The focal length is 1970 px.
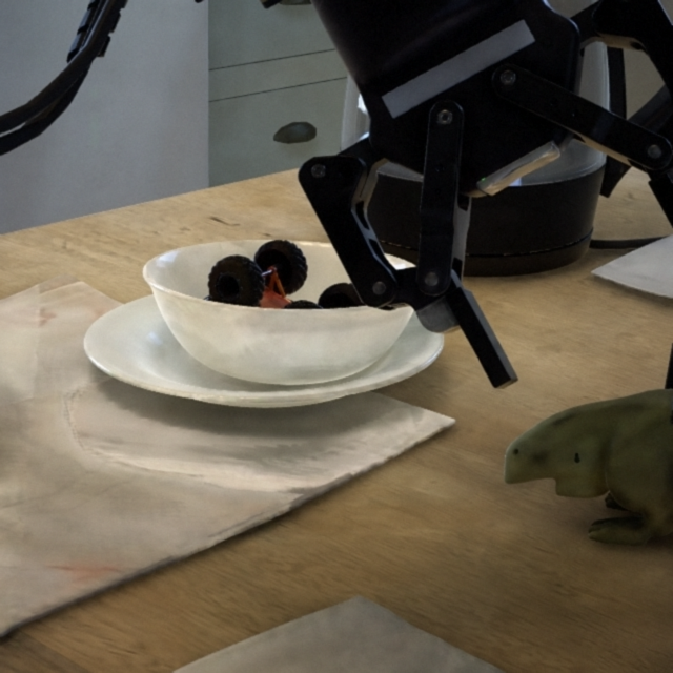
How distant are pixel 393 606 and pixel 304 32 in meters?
1.942

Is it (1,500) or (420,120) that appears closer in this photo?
(420,120)

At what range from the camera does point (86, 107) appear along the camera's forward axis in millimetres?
2248

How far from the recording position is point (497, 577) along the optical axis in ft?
2.477

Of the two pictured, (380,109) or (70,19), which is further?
(70,19)

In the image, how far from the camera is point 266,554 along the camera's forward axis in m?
0.769

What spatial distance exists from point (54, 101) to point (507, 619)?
10.54 inches

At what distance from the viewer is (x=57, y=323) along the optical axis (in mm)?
1010

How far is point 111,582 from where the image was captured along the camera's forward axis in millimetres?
737

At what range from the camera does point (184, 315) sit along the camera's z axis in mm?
906

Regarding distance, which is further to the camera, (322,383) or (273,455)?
(322,383)

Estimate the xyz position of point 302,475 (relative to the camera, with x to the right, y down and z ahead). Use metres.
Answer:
(-0.014, 0.059, 0.834)

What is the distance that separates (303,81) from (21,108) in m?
2.075

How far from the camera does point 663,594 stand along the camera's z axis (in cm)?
74.5

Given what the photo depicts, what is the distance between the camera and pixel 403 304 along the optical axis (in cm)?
70.7

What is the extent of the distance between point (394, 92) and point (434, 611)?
19.1 centimetres

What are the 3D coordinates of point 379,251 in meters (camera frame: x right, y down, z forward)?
(0.016, -0.031, 0.721)
